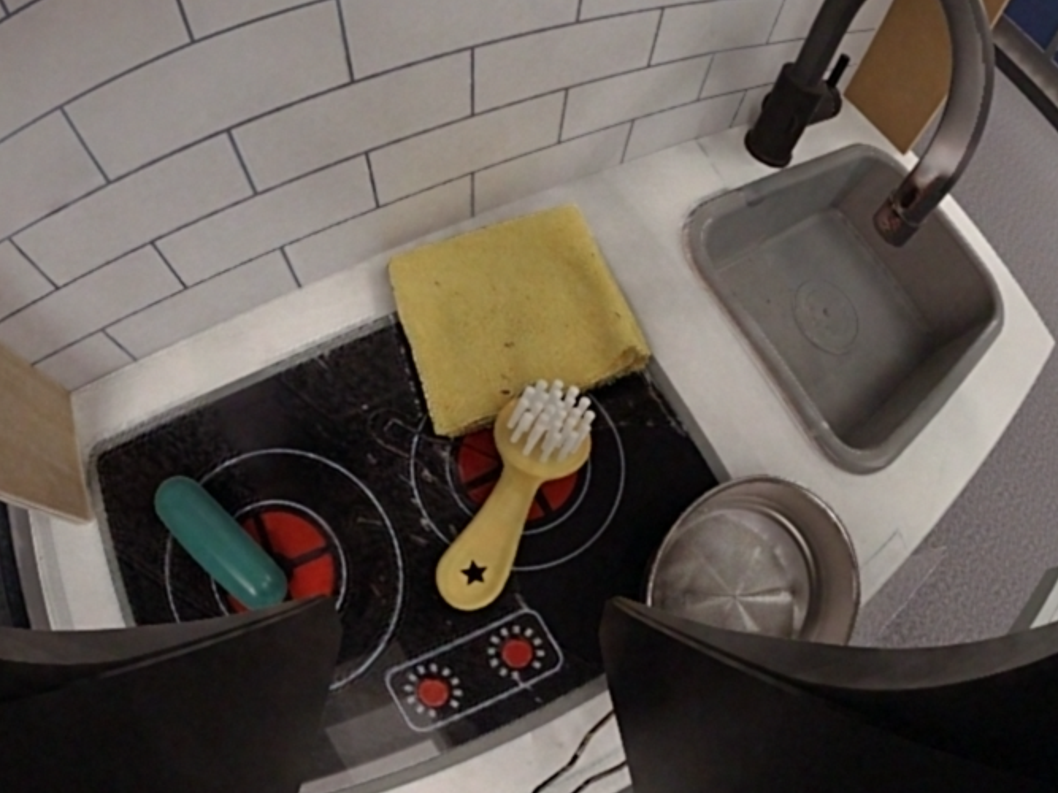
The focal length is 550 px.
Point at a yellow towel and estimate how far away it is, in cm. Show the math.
Pixel: (465, 346)
Endpoints: (412, 350), (615, 282)
Size in pixels = √((615 − 412)² + (350 − 282)²) = 214 px
True size ≈ 10.3 cm
Distance from the camera = focal length × true size / size in pixels = 550 × 10.3 / 214 = 26.5 cm
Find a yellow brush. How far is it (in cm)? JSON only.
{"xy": [560, 449], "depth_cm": 21.5}
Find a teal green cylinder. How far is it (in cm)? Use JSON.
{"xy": [195, 509], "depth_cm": 19.0}
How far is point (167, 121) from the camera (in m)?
0.160
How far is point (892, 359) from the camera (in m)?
0.331
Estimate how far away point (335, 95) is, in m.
0.189
